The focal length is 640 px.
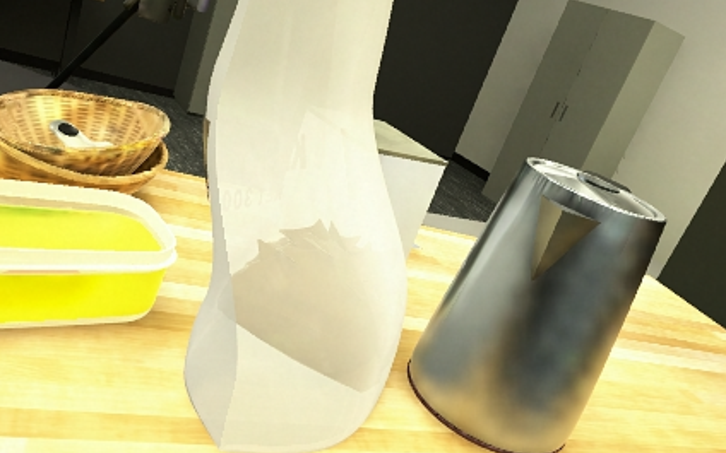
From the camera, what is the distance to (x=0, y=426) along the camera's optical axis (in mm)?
366

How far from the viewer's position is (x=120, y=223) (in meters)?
0.562

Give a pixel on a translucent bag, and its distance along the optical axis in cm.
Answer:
[285,65], 38.9 cm

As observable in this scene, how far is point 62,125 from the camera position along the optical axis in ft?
2.219

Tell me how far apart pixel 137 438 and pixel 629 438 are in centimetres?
45.8

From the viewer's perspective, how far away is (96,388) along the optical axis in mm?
423

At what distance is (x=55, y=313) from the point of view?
1.492 feet

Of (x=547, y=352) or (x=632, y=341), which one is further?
(x=632, y=341)

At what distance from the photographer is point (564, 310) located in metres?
0.474

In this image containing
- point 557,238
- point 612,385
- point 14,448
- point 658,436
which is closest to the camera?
point 14,448

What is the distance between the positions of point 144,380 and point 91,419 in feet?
0.182

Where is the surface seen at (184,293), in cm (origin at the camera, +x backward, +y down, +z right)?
(-57.6, 6.1, -16.2)

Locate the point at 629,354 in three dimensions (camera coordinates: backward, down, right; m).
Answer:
(-0.812, 0.165, 0.341)

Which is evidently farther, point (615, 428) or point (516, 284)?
point (615, 428)

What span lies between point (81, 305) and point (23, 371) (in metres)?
0.064

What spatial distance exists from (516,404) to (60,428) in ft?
1.062

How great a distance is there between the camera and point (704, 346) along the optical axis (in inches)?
37.33

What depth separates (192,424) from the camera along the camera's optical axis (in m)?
0.422

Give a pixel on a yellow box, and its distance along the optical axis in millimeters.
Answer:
[9, 274], 420 millimeters

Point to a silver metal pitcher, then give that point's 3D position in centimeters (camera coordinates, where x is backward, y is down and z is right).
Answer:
(524, 308), at (-48.1, 6.3, 12.3)
